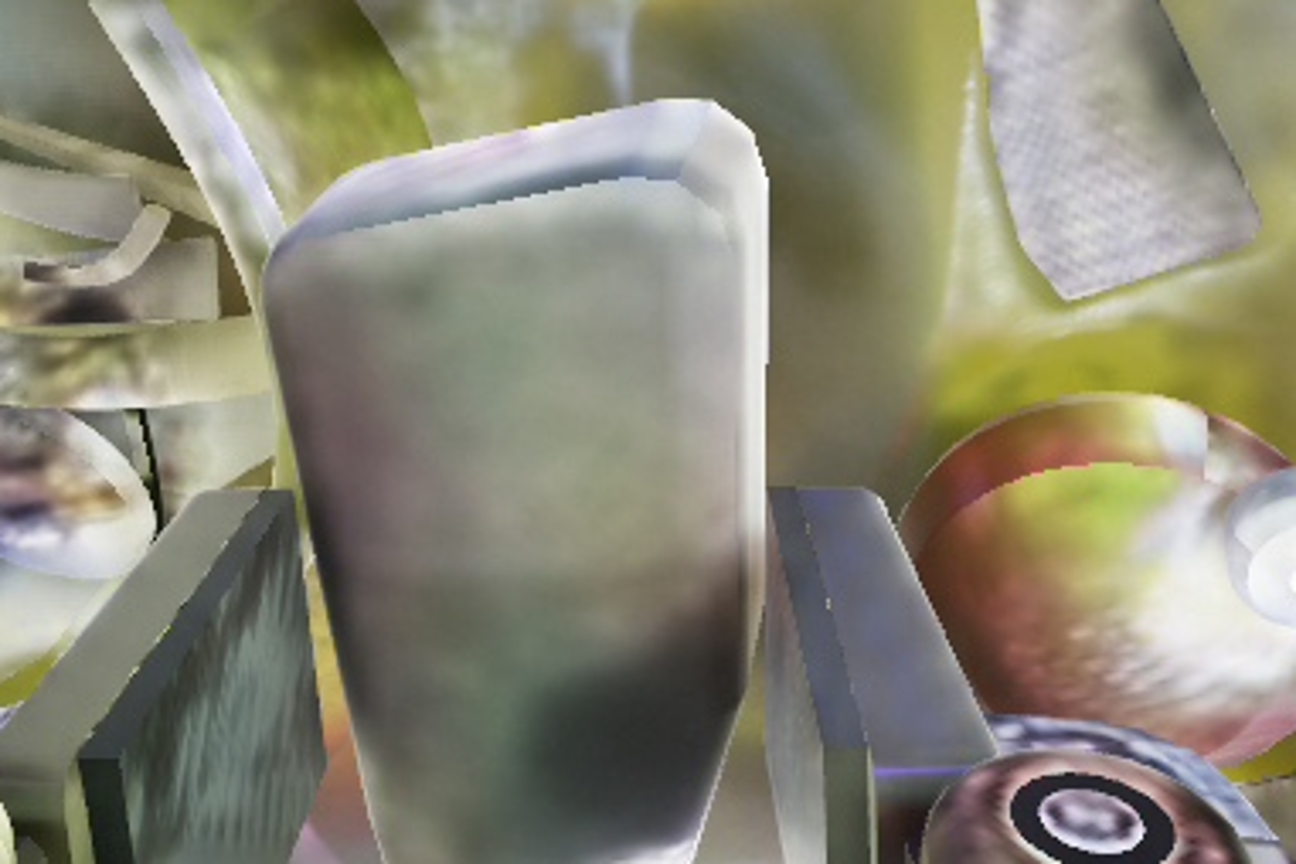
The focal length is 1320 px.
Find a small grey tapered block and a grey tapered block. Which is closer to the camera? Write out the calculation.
Small grey tapered block: at (1086, 45), depth ≈ 12.5 cm
Grey tapered block: at (573, 695), depth ≈ 9.0 cm
Compare the depths: 9.0 < 12.5
Closer to the camera: grey tapered block
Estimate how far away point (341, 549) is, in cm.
8.8
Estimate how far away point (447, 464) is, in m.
0.08
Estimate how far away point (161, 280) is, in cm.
15.7
